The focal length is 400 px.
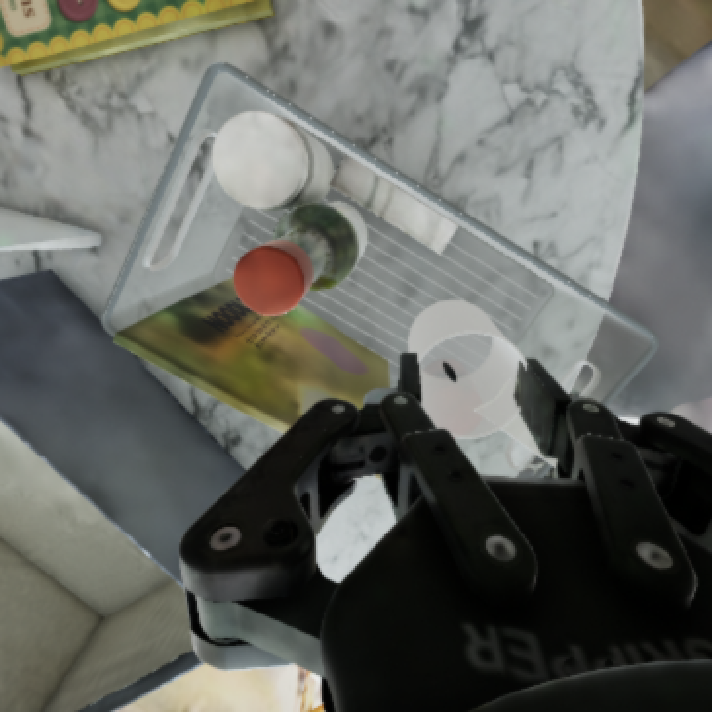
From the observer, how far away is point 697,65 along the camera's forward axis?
404 millimetres

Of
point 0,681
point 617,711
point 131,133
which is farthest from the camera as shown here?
point 0,681

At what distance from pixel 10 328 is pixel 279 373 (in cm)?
20.4

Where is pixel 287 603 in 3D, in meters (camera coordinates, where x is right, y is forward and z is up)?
(-0.011, 0.075, -0.041)

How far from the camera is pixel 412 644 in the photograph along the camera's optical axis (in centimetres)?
6.2

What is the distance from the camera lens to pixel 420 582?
7.0cm

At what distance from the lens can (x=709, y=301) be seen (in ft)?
1.875

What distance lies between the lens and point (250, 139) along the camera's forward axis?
193 mm

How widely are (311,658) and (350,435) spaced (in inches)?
2.02

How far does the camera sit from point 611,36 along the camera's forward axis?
9.20 inches

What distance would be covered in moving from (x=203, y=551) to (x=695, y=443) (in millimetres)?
118

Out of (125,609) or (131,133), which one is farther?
(125,609)

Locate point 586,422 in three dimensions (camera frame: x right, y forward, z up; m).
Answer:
(0.066, 0.108, -0.017)

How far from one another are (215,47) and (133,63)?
6.1 centimetres

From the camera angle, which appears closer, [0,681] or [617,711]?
[617,711]

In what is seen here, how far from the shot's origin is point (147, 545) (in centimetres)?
29.2

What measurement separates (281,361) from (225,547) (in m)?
0.163

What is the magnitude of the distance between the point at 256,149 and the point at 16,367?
0.711ft

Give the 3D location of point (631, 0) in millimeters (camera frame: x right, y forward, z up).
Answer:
(186, 225, 240)

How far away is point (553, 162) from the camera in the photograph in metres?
0.269

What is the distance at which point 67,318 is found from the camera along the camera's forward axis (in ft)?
1.080

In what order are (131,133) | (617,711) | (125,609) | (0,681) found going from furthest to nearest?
(125,609) → (0,681) → (131,133) → (617,711)
